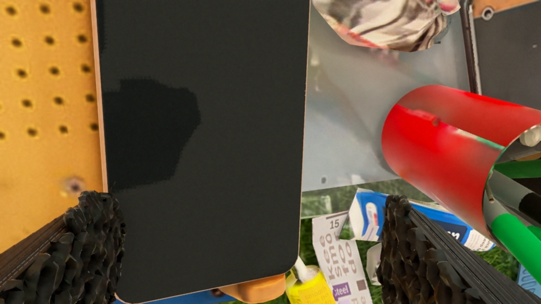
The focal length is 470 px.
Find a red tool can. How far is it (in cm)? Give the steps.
Location: (422, 132)
Edges: (443, 207), (472, 92)
Size in the image = √((472 − 443)² + (207 − 92)²) = 119 px
Actual size ≈ 6.7 cm
Distance = focal length × actual size ÷ size in the image = 470 × 6.7 ÷ 119 = 26.5 cm
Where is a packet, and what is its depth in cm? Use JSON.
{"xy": [344, 280], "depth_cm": 32.7}
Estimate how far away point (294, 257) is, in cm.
19.1
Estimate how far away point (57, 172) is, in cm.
16.7
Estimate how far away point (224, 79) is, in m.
0.16
